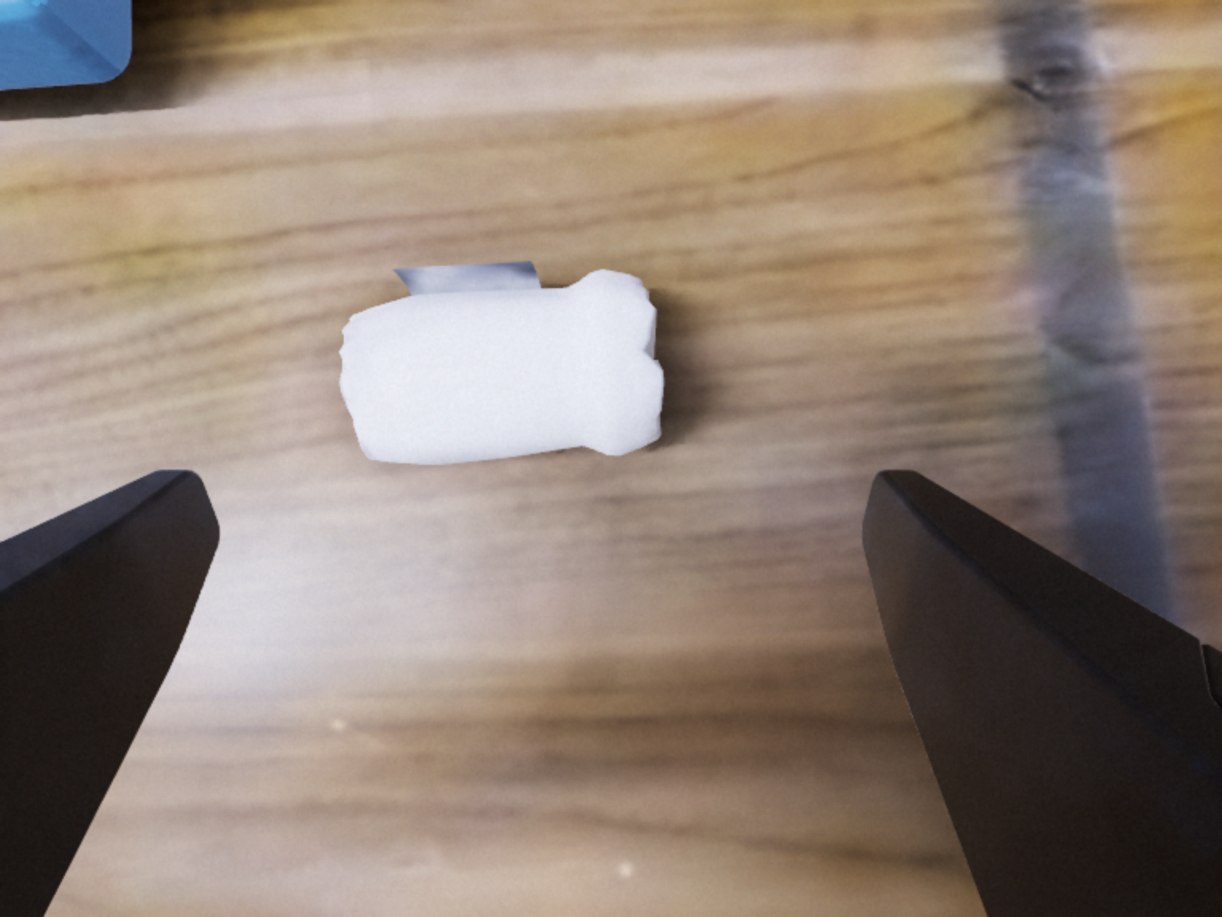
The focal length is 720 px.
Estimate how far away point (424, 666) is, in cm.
14.8
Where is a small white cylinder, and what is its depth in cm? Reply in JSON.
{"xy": [419, 390], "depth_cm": 12.3}
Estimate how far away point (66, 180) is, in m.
0.157
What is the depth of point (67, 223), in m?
0.156
